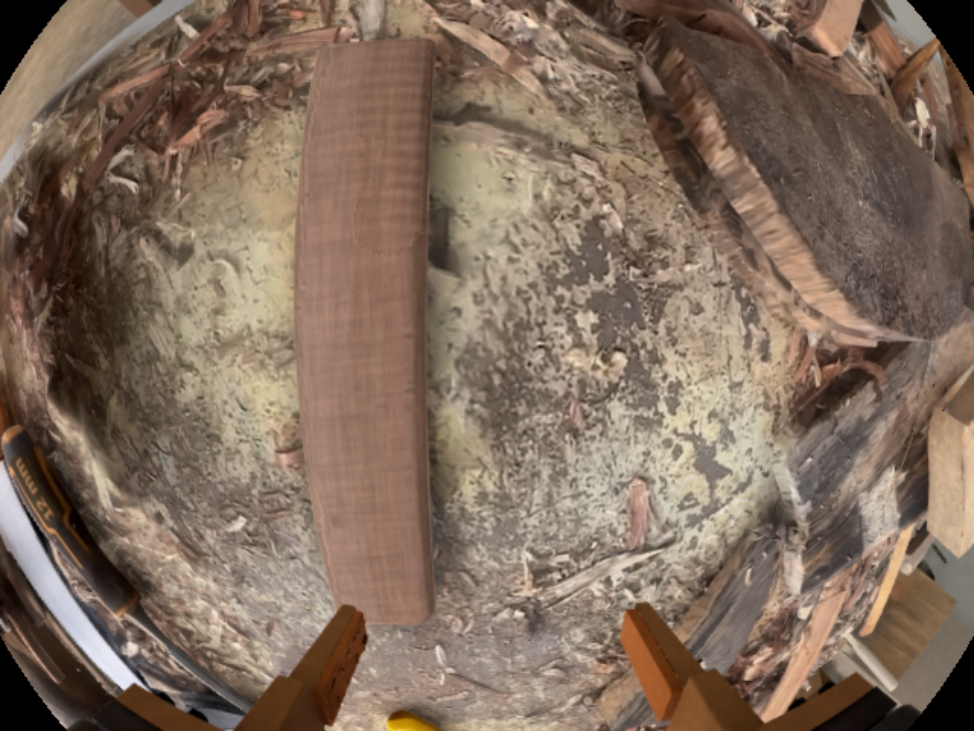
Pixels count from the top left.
Teleop check — nudging the hand 60 mm forward, would it still be short of the brown wood strip seen at (382, 169)?
No.
What do the fingertips have to move, sideways, up/down and forward/back, to reach the dark grey wood offcut seen at (731, 612), in millimetres?
Right by 155 mm / down by 87 mm / forward by 87 mm.
how far is the hand from the dark wood slab seen at (767, 156) at the finger tips
Give it in millimetres.
Approx. 179 mm.
Please report the distance between the lens and the wood shavings seen at (134, 125). Give it in millimetres.
Approx. 102 mm.
From the fingertips, how far forward (along the gripper axis) is the spot at pixel (582, 162), in millimetres?
Approx. 56 mm.
